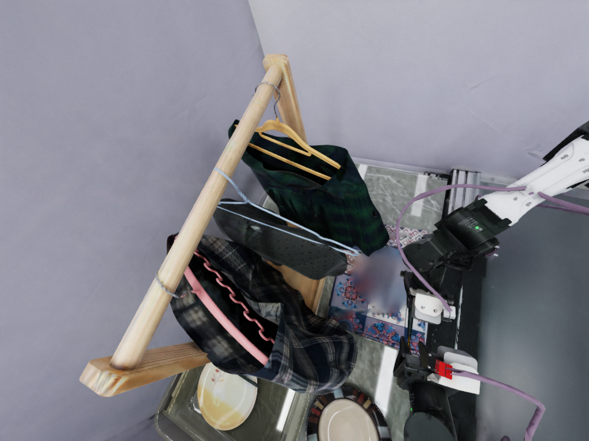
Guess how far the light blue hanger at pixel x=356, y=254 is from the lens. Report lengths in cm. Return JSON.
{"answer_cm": 38.3}
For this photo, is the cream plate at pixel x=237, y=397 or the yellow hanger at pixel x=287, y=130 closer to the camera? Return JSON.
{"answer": "yellow hanger"}
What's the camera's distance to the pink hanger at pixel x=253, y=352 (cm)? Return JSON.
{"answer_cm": 28.5}
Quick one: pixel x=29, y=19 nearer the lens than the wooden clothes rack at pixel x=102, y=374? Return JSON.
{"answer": false}
